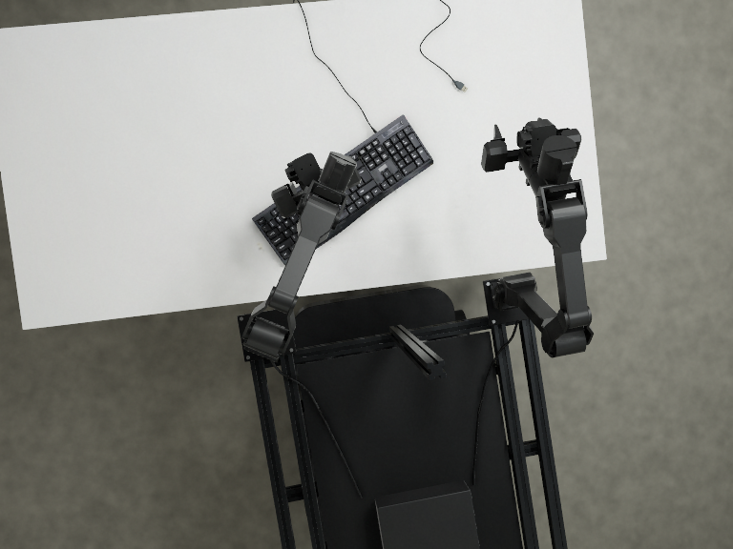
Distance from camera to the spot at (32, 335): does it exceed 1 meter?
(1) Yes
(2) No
(1) Yes
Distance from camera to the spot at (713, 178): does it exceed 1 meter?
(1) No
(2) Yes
(2) Yes
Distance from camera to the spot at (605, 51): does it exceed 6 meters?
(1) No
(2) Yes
(1) No
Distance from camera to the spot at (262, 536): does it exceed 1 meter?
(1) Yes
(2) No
(1) Yes
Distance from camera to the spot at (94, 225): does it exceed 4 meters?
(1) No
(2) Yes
(1) No
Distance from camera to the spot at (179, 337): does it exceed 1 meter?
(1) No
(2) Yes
(2) Yes
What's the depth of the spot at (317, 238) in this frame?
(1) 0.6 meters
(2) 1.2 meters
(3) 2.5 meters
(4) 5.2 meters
(2) 1.2 meters
